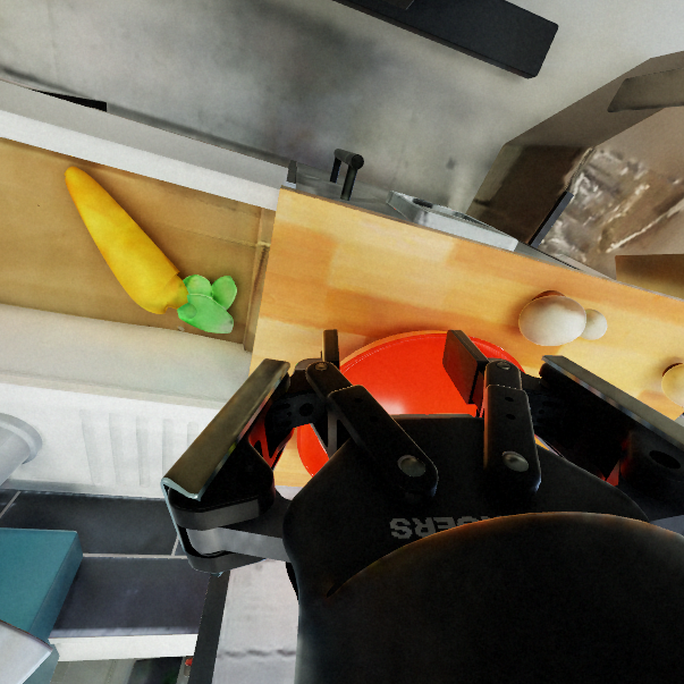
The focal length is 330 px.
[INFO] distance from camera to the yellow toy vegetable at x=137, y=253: 0.242 meters.
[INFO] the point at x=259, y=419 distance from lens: 0.098 meters.
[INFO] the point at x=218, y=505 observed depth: 0.071 meters.
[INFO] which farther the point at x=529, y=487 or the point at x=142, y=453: The point at x=142, y=453.
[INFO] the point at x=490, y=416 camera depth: 0.092 meters.
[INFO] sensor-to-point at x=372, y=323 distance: 0.219 meters.
